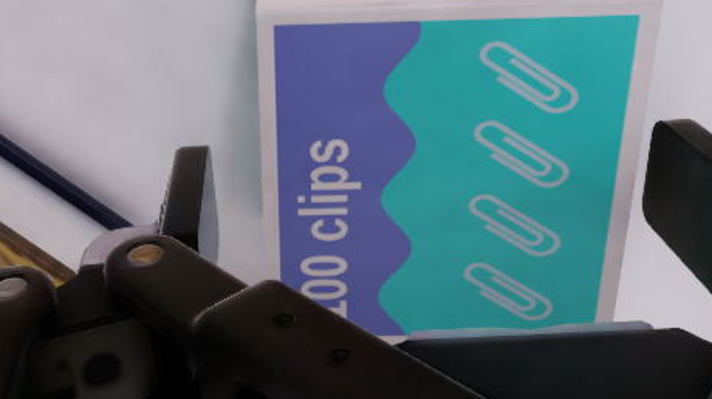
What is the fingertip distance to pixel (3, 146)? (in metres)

0.11 metres

